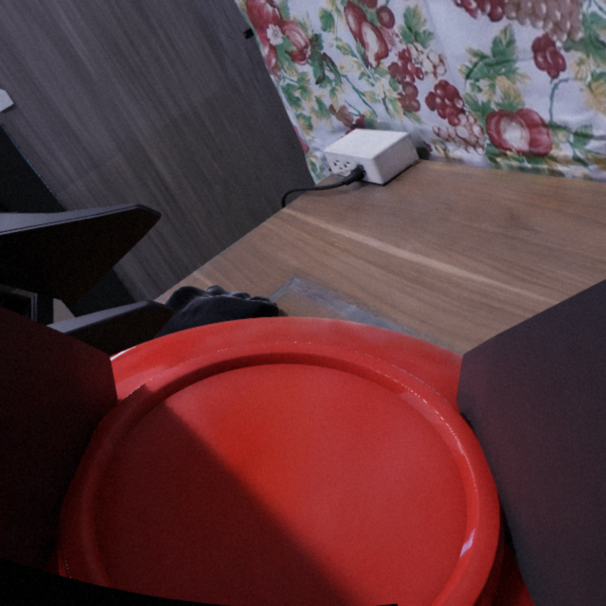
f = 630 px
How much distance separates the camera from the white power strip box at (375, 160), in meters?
The white power strip box at (375, 160) appears at a camera distance of 0.857 meters.

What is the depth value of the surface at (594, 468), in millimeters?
The z-distance from the camera to the surface at (594, 468) is 63 millimeters.

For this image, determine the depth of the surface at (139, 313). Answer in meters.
Seen from the camera, the surface at (139, 313) lies at a depth of 0.238 meters.

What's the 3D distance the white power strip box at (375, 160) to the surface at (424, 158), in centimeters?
A string stretched from the white power strip box at (375, 160) to the surface at (424, 158) would measure 10.0 centimeters.

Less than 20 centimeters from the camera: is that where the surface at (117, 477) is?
yes

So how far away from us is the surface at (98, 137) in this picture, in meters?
From where the picture was taken, the surface at (98, 137) is about 1.923 meters away.

